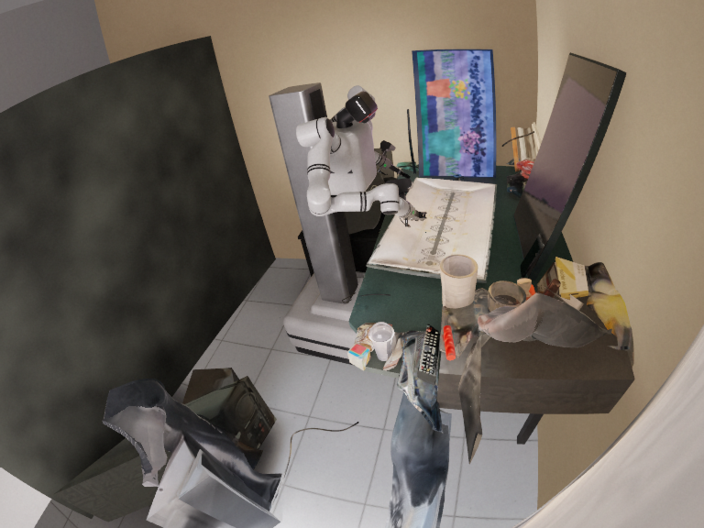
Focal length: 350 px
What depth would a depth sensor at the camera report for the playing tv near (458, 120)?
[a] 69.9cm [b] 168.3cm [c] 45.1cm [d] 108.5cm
b
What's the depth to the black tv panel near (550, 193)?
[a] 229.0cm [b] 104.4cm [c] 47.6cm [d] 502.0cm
b
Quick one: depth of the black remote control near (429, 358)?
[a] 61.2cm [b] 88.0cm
b
